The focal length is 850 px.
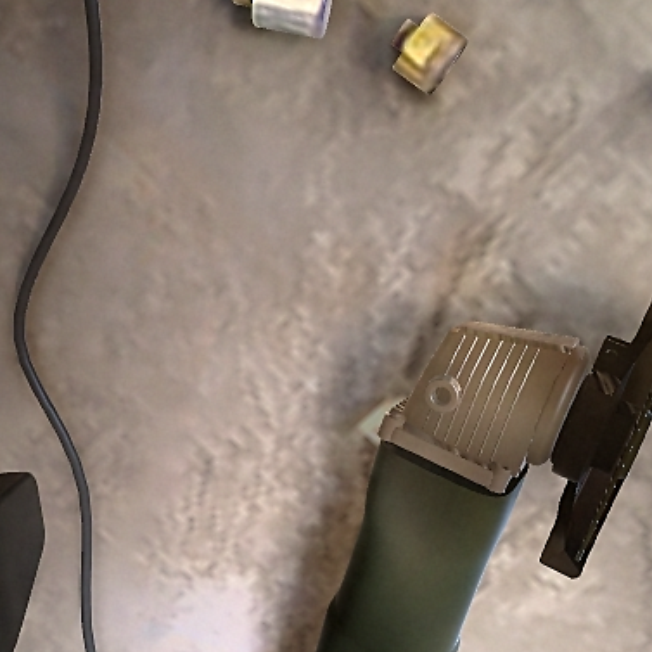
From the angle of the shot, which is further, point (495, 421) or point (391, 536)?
point (391, 536)

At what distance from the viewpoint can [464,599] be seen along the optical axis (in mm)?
377

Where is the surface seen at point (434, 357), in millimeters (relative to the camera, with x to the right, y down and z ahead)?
(46, 13, 358)

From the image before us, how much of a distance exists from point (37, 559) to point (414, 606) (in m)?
0.29

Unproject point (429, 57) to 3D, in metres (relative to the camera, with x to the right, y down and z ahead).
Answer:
(0.042, -0.107, 0.343)

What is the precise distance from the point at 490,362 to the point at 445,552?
8.4cm

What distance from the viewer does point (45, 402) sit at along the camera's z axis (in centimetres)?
42.6

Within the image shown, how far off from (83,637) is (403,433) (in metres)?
0.24

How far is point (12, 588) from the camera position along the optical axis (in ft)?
0.32

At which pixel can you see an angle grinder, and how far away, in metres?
[403, 542], 0.365 metres

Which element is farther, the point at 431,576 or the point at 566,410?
the point at 431,576

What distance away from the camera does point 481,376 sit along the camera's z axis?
0.34 m

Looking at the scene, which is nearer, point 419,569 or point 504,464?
point 504,464

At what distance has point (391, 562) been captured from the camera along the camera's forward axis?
371 mm

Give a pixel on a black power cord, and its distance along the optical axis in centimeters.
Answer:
[23,293], 40.8 centimeters

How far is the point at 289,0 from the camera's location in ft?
1.12

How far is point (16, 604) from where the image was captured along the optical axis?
97 millimetres

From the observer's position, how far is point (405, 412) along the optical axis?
366 millimetres

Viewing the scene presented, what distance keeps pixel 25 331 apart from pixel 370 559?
20.3 cm
